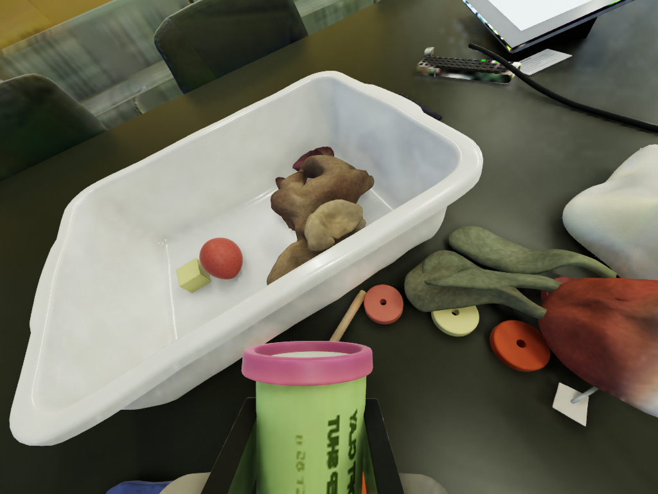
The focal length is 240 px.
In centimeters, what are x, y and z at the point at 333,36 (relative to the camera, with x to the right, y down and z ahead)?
(1.2, -61.6, 69.2)

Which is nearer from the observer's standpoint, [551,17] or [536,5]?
[551,17]

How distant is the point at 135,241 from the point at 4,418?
0.733ft

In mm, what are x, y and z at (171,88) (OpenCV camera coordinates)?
(-960, -964, 1438)

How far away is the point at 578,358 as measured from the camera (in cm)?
14.6

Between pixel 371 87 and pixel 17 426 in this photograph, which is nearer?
pixel 17 426

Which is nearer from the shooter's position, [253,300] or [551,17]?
[253,300]

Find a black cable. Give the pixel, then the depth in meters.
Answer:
(610,117), 0.295 meters

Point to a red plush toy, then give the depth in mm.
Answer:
(586, 312), 142 mm

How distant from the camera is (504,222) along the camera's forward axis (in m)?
0.25

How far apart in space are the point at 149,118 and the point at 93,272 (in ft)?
2.05

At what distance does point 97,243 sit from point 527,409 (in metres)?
0.42

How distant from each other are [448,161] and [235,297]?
0.26m

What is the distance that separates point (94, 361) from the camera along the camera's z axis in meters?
0.19

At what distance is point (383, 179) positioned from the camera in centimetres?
29.8

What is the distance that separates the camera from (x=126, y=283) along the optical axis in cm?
26.4

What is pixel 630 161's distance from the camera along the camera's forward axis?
22.5cm

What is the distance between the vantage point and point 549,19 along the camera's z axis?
0.37 m

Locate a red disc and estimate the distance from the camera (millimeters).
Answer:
[375, 296], 229 millimeters

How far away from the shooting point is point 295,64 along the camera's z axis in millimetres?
637
